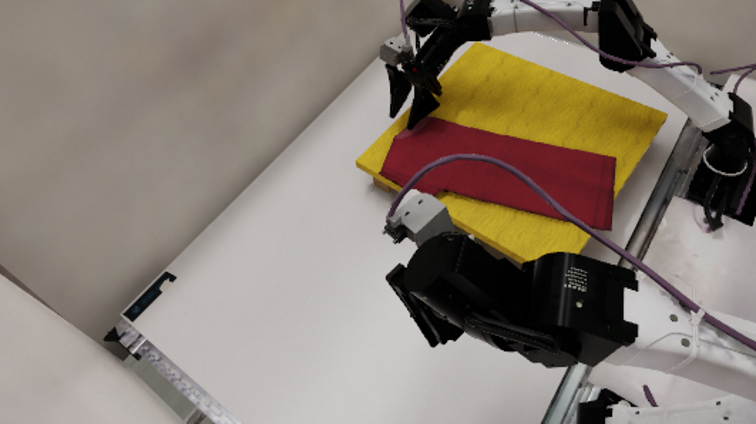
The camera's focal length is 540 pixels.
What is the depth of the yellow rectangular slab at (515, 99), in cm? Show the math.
Physical span ≈ 42.6 cm
Edges: (448, 69), (641, 157)
Span in the image = √((641 - 448)² + (157 - 69)²) = 212 px
Depth = focal length × physical span / span in the image = 540 × 42.6 / 212 = 108.5 cm
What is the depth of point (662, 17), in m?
1.23
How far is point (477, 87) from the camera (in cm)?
116.7
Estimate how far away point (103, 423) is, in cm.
42.9
